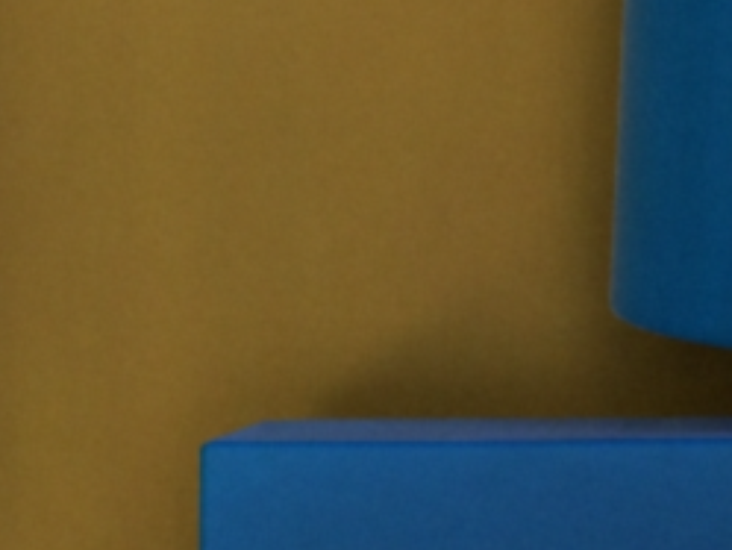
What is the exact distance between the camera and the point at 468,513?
11.6cm

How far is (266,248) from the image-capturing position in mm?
153

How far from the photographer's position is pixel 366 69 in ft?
0.495

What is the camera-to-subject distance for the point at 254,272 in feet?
0.503

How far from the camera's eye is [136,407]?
0.156 metres

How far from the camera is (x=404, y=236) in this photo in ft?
0.499

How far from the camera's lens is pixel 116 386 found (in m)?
0.155

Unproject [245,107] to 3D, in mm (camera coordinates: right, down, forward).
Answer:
(-8, -12, 152)

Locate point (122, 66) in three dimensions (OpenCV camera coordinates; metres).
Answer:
(-0.017, -0.015, 0.152)

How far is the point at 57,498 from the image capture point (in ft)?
0.515

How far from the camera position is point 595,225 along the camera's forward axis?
0.151 meters

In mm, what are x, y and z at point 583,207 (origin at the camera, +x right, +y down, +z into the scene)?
(15, -5, 151)
